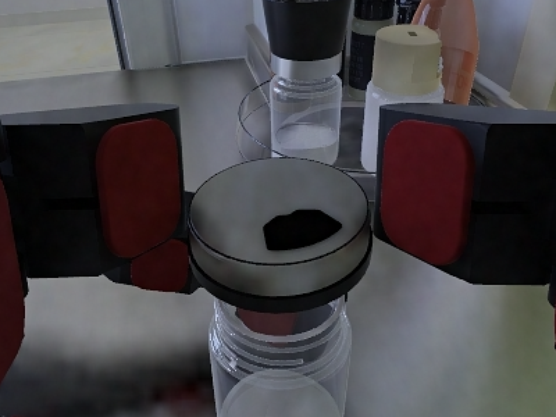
* **nearest to cam (point column 152, row 375|the beige cap seen at column 417, row 46):** point column 152, row 375
* **distance from the black grinder cap seen at column 323, row 11 to point column 110, row 79:** 373 mm
* **which farther point column 134, row 307 vs point column 325, row 188:** point column 134, row 307
* **Distance (the beige cap seen at column 417, row 46, point column 407, row 242):** 223 mm
